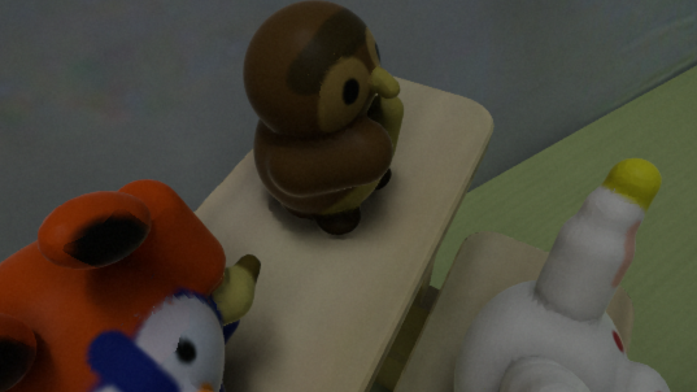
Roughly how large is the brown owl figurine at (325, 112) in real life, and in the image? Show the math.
Physical size ≈ 4.7 cm
Opposite edges: (310, 0), (343, 234)
Apparent size = √((343 − 310)² + (234 − 0)²) = 236 px
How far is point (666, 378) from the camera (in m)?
0.22
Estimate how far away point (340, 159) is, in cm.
8.5
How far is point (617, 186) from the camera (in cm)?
7.9
